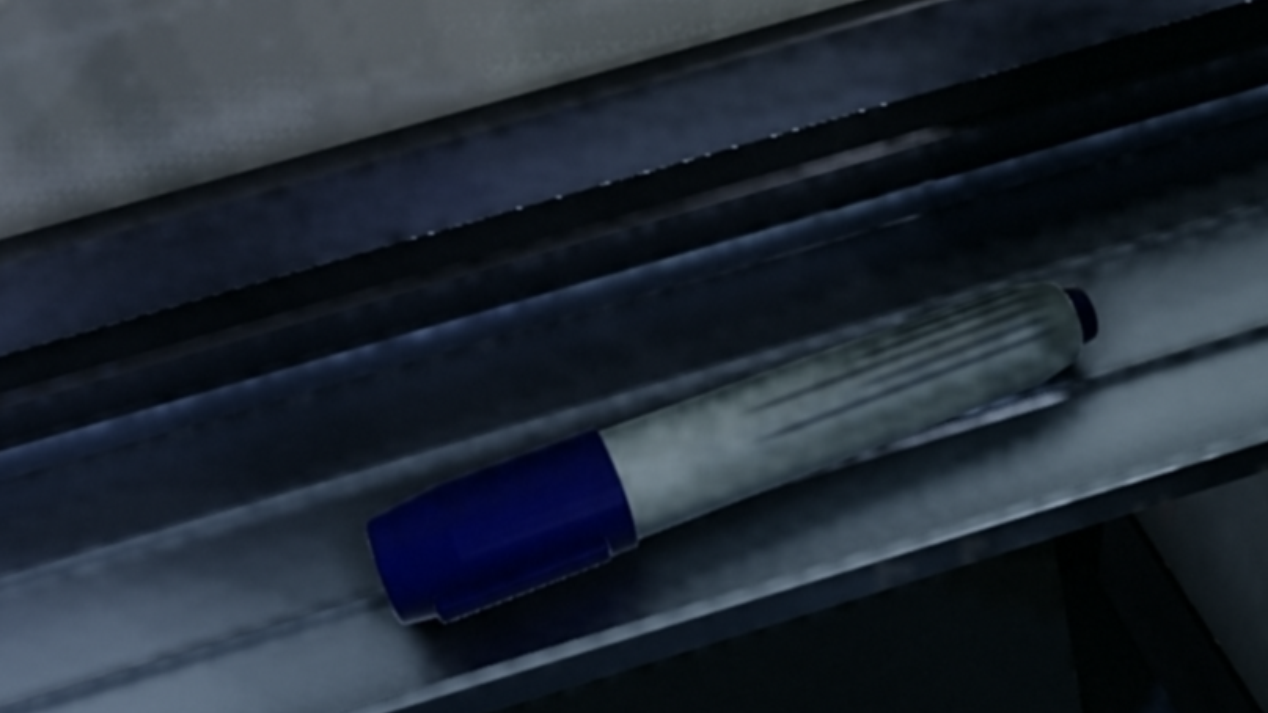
how big is the marker near (530,526) lengthwise
Use a full sentence.
=> In real life, the marker near (530,526) is about 12.2 cm long.
How wide do my fingers need to spread to hold the marker near (530,526)? Use a full sentence.
=> A grasp on the marker near (530,526) requires a jaw opening of about 1.8 cm.
Estimate depth: the marker near (530,526). Use a full sentence.
=> From where the picture was taken, the marker near (530,526) is about 21.4 cm away.
